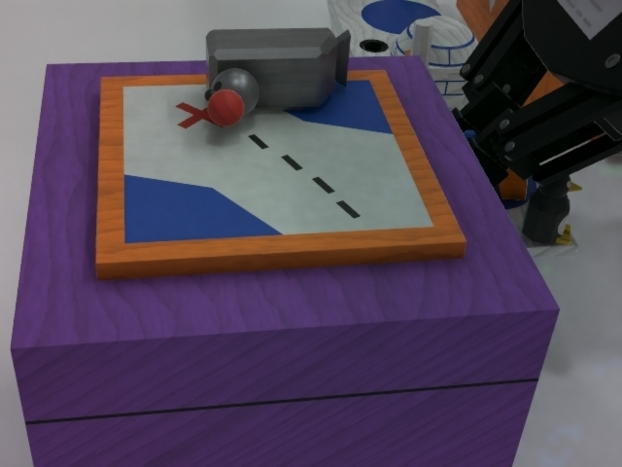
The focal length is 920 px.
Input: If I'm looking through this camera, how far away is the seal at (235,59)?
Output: 0.228m
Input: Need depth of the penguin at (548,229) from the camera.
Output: 0.319m
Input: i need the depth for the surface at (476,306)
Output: 0.192m
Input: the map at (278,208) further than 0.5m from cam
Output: no
